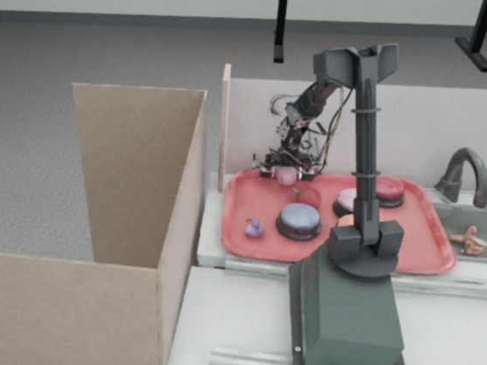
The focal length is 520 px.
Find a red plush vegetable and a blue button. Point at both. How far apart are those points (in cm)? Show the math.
Red plush vegetable: at (310, 193), depth ≈ 104.4 cm
Blue button: at (306, 219), depth ≈ 98.5 cm
Difference in the image plane ≈ 5.4 cm
Depth difference = 104.4 - 98.5 = 5.9 cm
Total distance = sqrt(difference in the image plane^2 + depth difference^2) = sqrt(5.4^2 + 5.9^2) = 8.0 cm
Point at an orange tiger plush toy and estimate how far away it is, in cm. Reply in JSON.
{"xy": [472, 242], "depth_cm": 103.3}
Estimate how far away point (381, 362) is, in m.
0.68
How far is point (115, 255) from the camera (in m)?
1.41
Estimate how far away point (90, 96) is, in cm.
115.6
